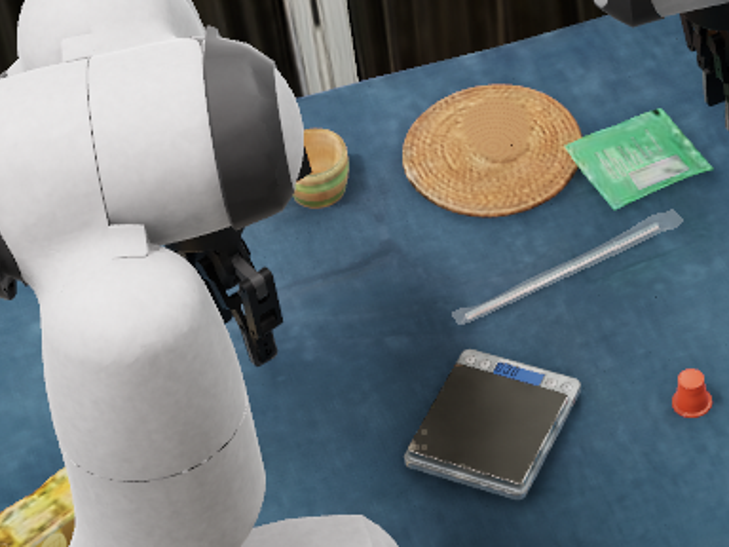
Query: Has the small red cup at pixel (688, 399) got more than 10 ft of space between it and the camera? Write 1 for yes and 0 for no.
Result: 0
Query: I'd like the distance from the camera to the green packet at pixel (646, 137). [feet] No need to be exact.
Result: 8 ft
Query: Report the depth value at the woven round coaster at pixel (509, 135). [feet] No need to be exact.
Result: 8 ft
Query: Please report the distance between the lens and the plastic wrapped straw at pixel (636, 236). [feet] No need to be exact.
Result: 8 ft
